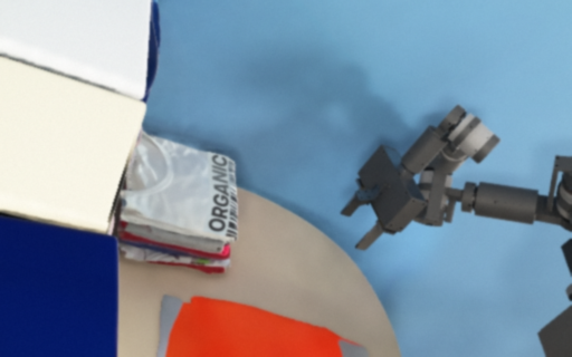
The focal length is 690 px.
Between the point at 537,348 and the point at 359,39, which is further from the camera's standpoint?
the point at 537,348

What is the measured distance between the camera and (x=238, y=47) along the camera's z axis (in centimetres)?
132.9

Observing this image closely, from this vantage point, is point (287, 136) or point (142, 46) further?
point (287, 136)

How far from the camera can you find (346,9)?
1.283 metres

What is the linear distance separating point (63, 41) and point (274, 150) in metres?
0.684

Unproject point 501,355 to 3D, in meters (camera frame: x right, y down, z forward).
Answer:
(0.703, 0.579, 2.242)

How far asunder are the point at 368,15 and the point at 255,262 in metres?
0.551

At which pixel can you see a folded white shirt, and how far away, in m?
[201,200], 1.312 m

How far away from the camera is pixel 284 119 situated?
1.467 meters

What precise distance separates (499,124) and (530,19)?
10.52 inches

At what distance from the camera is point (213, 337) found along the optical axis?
4.136 feet

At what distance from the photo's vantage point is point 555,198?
4.642 feet

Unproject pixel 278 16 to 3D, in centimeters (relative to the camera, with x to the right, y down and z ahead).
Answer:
(-1.4, -30.5, 128.4)

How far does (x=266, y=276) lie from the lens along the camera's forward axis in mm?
1422

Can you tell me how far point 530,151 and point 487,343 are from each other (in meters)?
0.845

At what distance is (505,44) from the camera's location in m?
1.360

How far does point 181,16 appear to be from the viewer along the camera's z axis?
1272 millimetres

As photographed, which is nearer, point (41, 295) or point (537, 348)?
point (41, 295)
